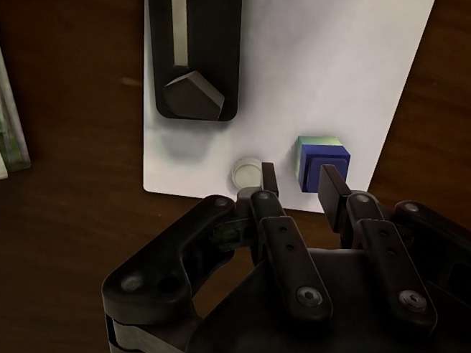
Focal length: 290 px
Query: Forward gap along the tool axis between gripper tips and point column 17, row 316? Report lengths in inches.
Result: 3.4
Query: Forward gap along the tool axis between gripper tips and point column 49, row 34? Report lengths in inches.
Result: 3.3
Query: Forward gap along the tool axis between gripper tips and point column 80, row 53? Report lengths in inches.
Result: 3.3
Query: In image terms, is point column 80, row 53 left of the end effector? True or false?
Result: True
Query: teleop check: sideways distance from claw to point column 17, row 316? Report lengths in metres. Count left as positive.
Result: +0.291
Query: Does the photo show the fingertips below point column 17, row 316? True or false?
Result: False
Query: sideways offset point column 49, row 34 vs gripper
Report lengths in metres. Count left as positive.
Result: +0.174
